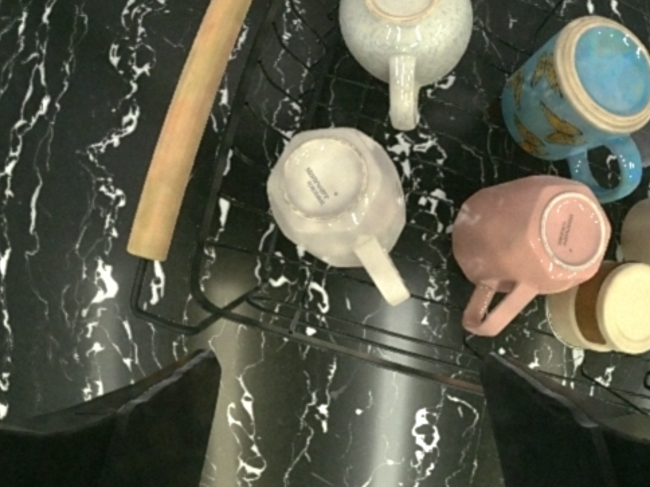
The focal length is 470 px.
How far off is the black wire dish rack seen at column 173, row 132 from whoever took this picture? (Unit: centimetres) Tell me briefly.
19.5 cm from the camera.
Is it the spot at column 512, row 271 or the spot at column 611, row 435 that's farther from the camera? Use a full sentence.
The spot at column 512, row 271 is the more distant one.
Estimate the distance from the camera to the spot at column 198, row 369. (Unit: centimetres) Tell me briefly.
It's roughly 12.5 cm from the lens.
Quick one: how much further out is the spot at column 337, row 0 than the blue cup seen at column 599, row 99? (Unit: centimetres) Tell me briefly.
14.5 cm farther.
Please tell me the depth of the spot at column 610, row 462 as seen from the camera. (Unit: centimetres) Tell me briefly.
I'd estimate 6.6 cm.
